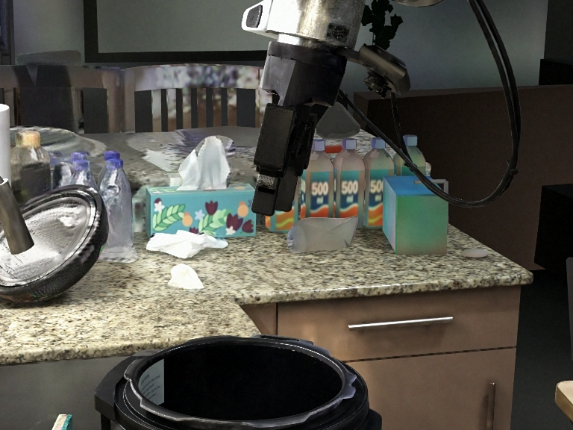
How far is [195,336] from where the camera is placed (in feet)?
5.48

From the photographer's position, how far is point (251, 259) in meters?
2.08

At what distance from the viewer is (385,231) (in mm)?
2274

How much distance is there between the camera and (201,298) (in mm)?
1848

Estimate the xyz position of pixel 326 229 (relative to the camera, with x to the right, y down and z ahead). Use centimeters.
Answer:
(7.8, 2.9, 214.2)

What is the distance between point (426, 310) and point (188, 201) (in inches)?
20.94

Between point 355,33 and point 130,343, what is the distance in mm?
762

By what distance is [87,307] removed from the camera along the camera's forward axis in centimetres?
179.1

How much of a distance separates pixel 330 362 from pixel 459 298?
1.00m

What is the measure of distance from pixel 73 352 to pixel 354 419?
2.517 feet

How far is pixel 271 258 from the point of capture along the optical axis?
209.0 cm

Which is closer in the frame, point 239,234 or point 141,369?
point 141,369

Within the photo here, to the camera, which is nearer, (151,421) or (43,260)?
(151,421)

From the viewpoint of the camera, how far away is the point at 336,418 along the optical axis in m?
0.95

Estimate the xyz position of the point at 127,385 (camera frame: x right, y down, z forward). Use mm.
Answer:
(-146, 157, 1006)

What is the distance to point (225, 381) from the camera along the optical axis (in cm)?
110.7

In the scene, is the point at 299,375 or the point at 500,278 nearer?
the point at 299,375
